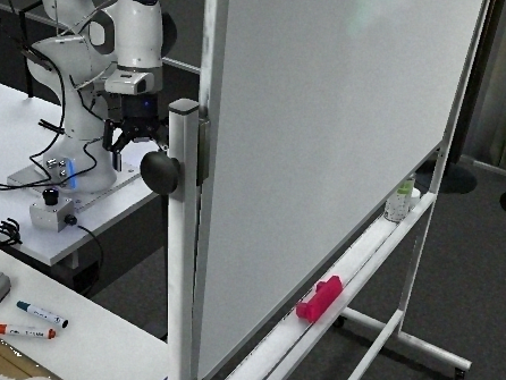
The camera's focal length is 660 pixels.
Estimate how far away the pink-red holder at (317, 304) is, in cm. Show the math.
True size ~ 13.6 cm
Edge pixels: (302, 318), (338, 276)
Size in the image = sqrt((338 - 302)**2 + (318 - 276)**2) = 55 px
Depth = focal length * true size / size in the image = 660 * 13.6 / 55 = 163.2 cm
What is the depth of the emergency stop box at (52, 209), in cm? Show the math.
True size ~ 10.5 cm
Edge pixels: (29, 214), (74, 206)
Size in the image = sqrt((74 - 29)**2 + (214 - 206)**2) = 46 px
Depth = focal length * true size / size in the image = 660 * 10.5 / 46 = 150.7 cm
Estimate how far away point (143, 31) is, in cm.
124.2
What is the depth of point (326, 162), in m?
1.16
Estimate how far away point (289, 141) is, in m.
0.99
